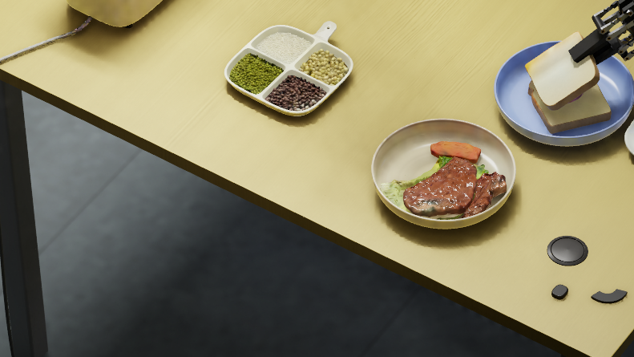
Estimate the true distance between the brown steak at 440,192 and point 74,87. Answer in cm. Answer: 60cm
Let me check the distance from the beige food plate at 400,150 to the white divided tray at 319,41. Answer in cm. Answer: 25cm
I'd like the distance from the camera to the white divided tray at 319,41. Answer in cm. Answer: 465cm
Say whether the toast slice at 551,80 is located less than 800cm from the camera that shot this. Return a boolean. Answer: true
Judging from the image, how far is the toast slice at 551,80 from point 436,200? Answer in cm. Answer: 28cm
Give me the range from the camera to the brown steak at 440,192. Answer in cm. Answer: 440cm
